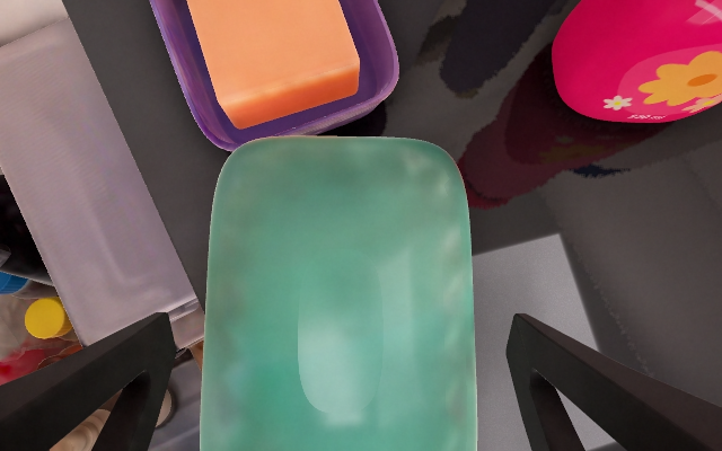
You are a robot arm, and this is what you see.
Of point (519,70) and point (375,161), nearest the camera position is point (375,161).
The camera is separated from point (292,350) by 108 millimeters.
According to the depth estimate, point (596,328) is 166 millimeters from the camera.
